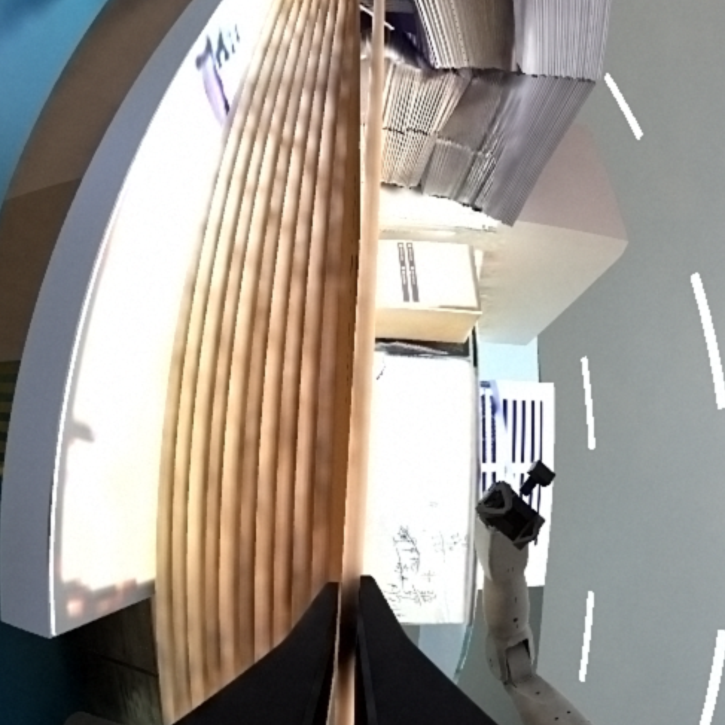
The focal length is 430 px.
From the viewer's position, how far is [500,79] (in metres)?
0.698

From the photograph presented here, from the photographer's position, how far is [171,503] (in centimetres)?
12.3

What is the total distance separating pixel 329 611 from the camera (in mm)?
78

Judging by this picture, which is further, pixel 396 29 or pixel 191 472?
pixel 396 29

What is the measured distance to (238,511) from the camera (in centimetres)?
12.3

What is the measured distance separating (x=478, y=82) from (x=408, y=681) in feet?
3.070

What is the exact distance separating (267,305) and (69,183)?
0.385 ft

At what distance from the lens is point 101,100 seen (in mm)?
168

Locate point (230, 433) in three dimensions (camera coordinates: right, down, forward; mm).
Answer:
(-41, 21, 125)

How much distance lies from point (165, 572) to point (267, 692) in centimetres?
8.6

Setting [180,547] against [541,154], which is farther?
[541,154]

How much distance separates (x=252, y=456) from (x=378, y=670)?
85 millimetres

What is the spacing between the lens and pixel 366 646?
5.9cm

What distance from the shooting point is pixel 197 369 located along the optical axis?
13.5 centimetres

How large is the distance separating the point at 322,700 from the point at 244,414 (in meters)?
0.088

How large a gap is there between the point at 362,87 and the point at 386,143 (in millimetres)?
177

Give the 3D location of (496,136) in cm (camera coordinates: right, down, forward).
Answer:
(29.3, -50.8, 83.4)

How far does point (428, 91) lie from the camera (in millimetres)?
740

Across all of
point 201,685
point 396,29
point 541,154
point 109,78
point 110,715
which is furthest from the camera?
point 541,154

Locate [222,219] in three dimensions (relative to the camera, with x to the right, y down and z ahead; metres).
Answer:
(-0.053, -0.056, 0.153)

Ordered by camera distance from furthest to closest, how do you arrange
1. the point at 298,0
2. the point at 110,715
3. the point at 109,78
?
the point at 110,715, the point at 298,0, the point at 109,78

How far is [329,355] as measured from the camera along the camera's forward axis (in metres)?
0.134
